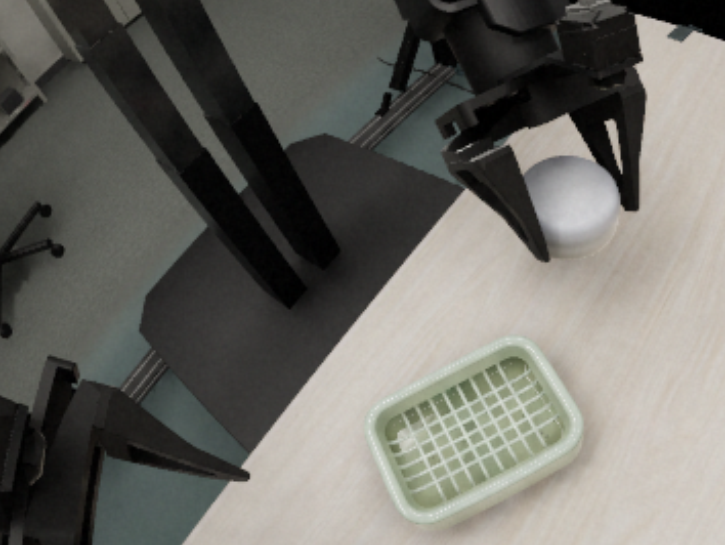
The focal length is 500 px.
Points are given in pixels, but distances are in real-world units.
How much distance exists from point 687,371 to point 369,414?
212 millimetres

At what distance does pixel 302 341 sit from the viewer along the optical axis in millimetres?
843

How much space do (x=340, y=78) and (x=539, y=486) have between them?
1.67m

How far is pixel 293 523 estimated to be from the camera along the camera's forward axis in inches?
12.22

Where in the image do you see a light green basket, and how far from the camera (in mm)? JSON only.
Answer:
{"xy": [545, 468], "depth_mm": 256}

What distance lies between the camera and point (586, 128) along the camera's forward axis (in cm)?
28.7

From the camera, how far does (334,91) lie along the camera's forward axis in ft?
5.52

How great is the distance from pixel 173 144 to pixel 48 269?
150.0 centimetres

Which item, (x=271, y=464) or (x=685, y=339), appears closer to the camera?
(x=685, y=339)

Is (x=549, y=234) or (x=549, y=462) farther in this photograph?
(x=549, y=234)

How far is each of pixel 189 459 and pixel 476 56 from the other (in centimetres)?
24.2

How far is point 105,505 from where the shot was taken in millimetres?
1074

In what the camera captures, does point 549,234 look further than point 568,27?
Yes

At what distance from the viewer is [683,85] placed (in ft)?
1.37

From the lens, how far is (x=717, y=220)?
0.33 metres

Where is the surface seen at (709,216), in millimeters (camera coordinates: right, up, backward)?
(274, 49, -332)

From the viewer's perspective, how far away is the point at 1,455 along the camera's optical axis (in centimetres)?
10.9

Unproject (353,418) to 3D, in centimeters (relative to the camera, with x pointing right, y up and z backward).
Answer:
(-0.8, -10.1, -34.0)
